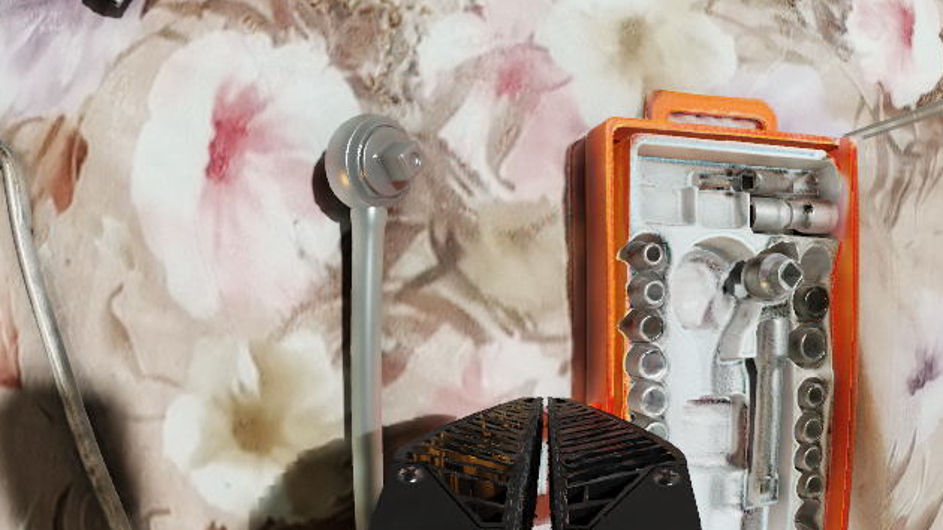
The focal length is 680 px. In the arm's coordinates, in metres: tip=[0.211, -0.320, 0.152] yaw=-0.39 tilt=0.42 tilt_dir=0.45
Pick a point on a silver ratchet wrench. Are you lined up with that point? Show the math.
Silver ratchet wrench: pixel (362, 181)
Going straight down, the gripper lands at: (498, 378)
Error right in the image ≈ -0.049 m
Error up in the image ≈ 0.065 m
Image right, in the arm's axes = (cos(yaw), sin(yaw)) = (cos(-0.39), sin(-0.39)) = (0.925, -0.380)
Image up, in the arm's axes = (-sin(yaw), cos(yaw)) = (0.380, 0.925)
Move = error right × image right + error up × image up = -0.049 × (0.925, -0.380) + 0.065 × (0.380, 0.925) = (-0.021, 0.079) m
Target = tip + move = (0.211, -0.320) + (-0.021, 0.079) = (0.190, -0.241) m
Length of the move = √((-0.021)² + 0.079²) = 0.082 m
Lined up (within 0.02 m)? 0.082 ≥ 0.02, so no
